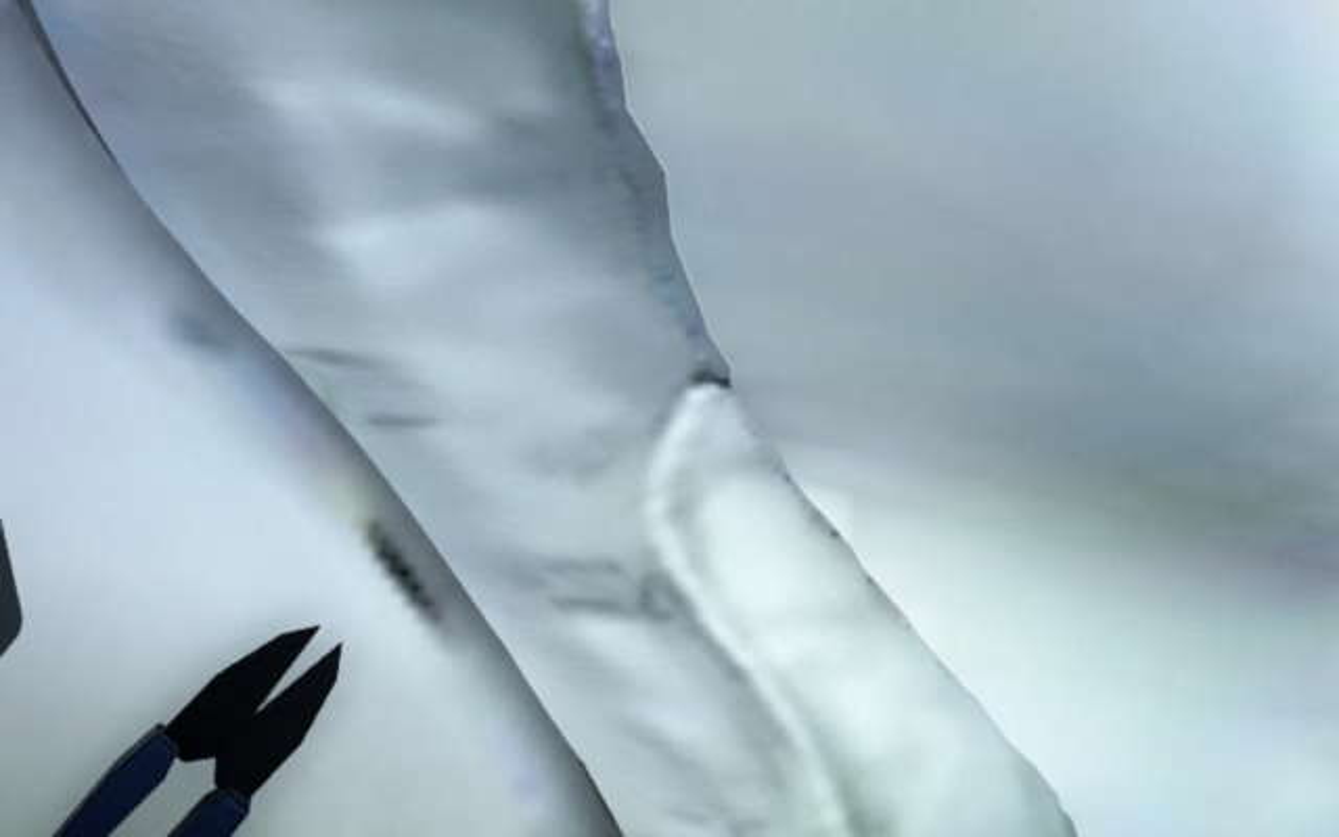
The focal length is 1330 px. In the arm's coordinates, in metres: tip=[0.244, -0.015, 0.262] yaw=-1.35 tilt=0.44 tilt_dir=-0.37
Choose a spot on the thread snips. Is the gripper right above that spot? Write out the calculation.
Thread snips: pixel (122, 789)
Where the gripper would land: (436, 365)
Gap right in the image ≈ -0.060 m
Gap up in the image ≈ -0.089 m
Image right, in the arm's axes = (cos(yaw), sin(yaw)) = (cos(-1.35), sin(-1.35)) = (0.219, -0.976)
Image up, in the arm's axes = (-sin(yaw), cos(yaw)) = (0.976, 0.219)
Move = gap right × image right + gap up × image up = -0.060 × (0.219, -0.976) + (-0.089) × (0.976, 0.219) = (-0.100, 0.039) m
Goal = tip + move = (0.244, -0.015) + (-0.100, 0.039) = (0.144, 0.024) m
Distance to move = √((-0.100)² + 0.039²) = 0.107 m
Lined up (within 0.02 m)? 0.107 ≥ 0.02, so no
